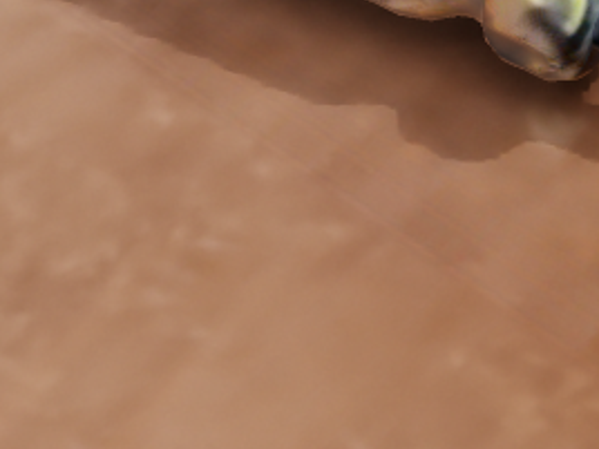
In this picture, how far from the camera is the spot at pixel (x=108, y=282)? I need it in centimeters.
42.7
More than 28 cm between the camera and the spot at pixel (x=486, y=23)?
Yep.
I'd like the distance from the camera to the spot at pixel (x=137, y=322). I need it in centimeters.
42.3
depth from camera for the spot at pixel (x=573, y=436)
I need it in centimeters.
41.1
